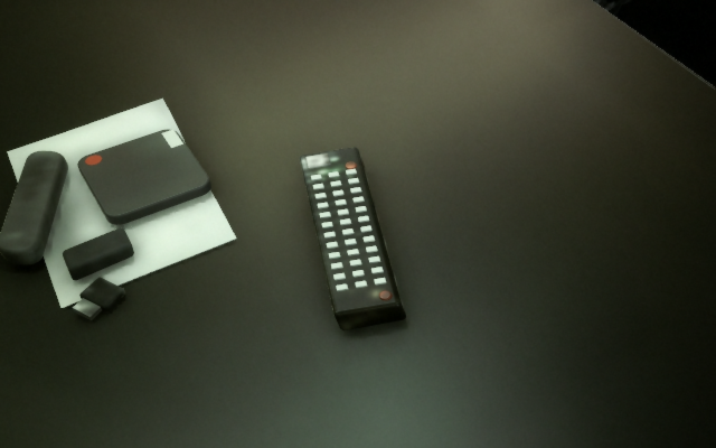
From where the picture was taken, the small plug located at (104, 295) is about 781 mm away.
As the crow flies, the small plug located at (104, 295) to the black remote control located at (349, 196) is 188 mm.
The camera is separated from the black remote control located at (349, 196) by 809 mm.
In the real scene, the small black block located at (113, 249) and the dark grey rounded bar located at (47, 184) are separated by 97 mm, point to point.
Depth comparison of the small black block located at (113, 249) and the spot at (30, 123): the farther is the spot at (30, 123).
The vector from the spot at (121, 234) to the spot at (153, 240) has a length of 25 mm.
